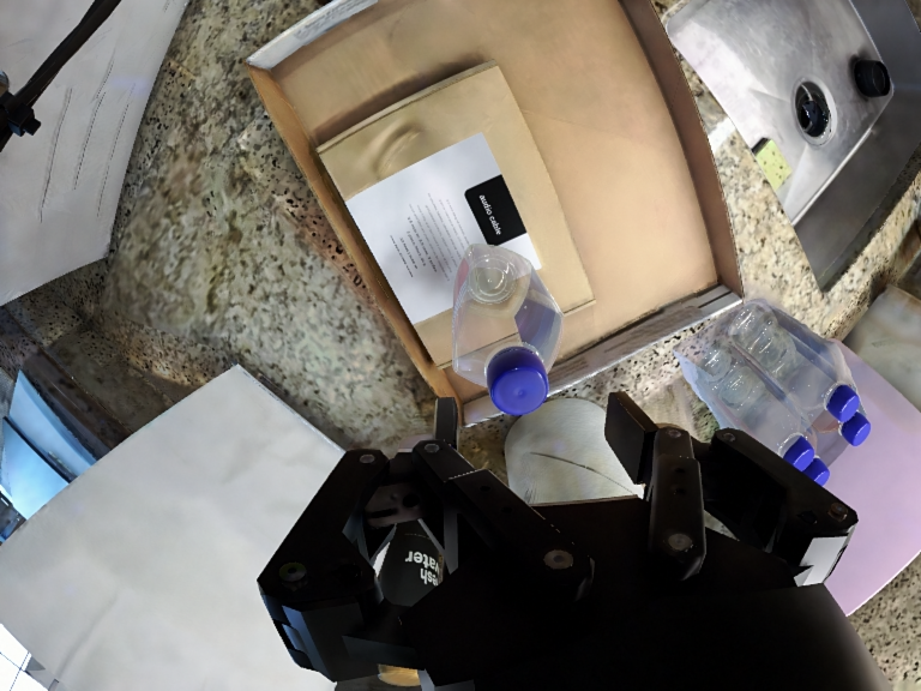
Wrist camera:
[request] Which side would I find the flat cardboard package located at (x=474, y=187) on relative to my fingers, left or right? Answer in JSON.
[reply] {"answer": "left"}
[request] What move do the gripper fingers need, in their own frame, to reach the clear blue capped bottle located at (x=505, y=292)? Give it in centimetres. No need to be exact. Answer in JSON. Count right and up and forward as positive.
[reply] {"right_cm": 0, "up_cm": 4, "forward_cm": 8}
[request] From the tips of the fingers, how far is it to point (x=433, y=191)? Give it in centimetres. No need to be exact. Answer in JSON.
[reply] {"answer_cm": 22}
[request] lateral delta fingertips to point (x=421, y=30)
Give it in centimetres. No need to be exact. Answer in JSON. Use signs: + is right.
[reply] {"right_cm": -6}
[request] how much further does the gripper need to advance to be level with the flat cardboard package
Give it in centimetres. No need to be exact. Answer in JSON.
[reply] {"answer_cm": 19}
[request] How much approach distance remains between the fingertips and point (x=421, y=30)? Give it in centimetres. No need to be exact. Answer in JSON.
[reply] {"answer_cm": 20}
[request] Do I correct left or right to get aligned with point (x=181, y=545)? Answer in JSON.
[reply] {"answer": "left"}
